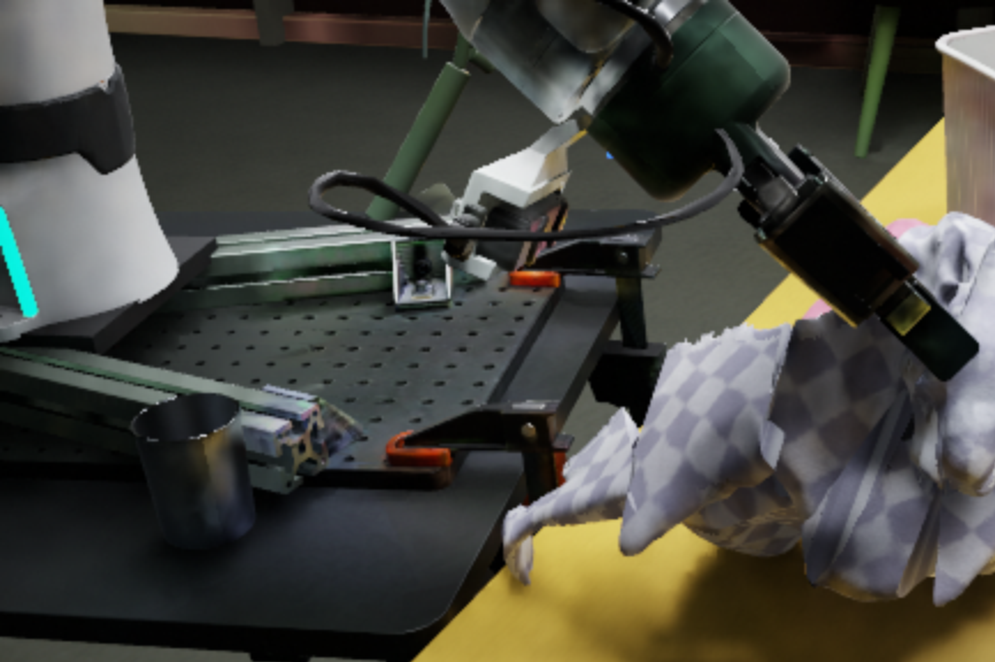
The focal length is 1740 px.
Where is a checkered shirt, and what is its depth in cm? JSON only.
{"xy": [830, 396], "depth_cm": 75.7}
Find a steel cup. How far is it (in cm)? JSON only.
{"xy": [207, 513], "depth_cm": 94.7}
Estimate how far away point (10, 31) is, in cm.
104.1
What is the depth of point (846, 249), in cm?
64.5
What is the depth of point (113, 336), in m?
1.108
